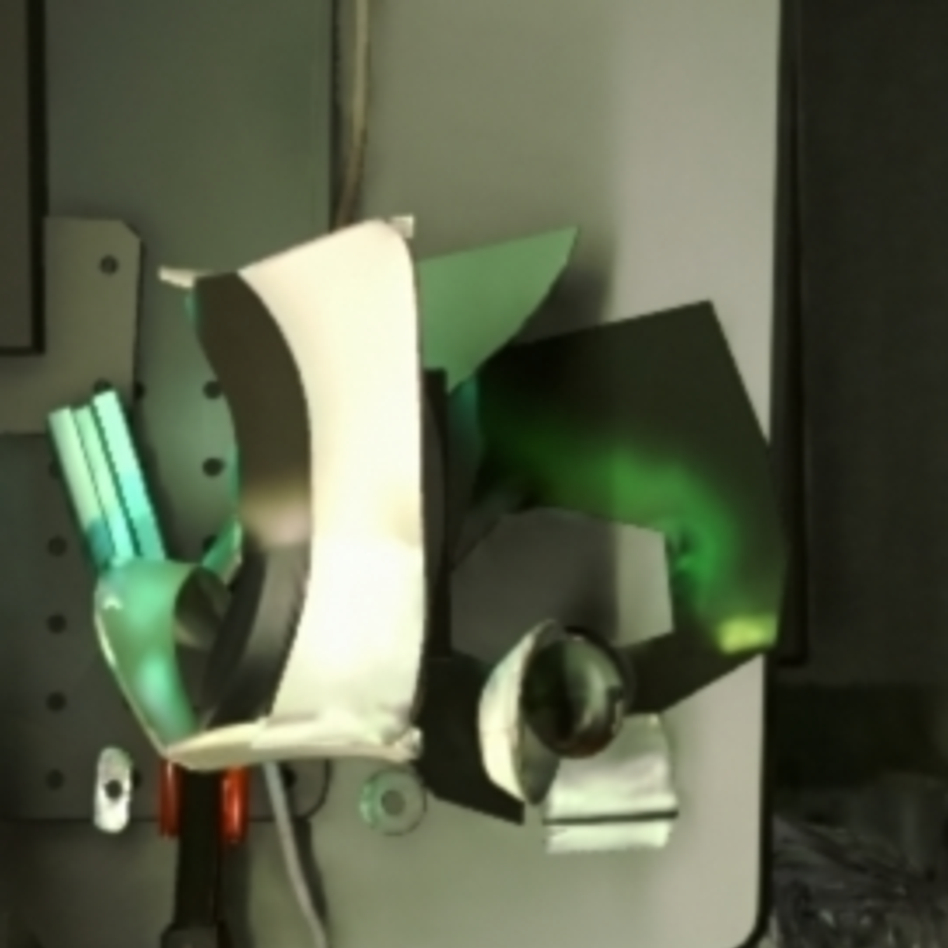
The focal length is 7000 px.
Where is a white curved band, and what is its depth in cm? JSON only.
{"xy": [320, 351], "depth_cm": 205.8}
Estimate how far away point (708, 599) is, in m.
2.25
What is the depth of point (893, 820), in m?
3.10
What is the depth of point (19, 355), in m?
2.25
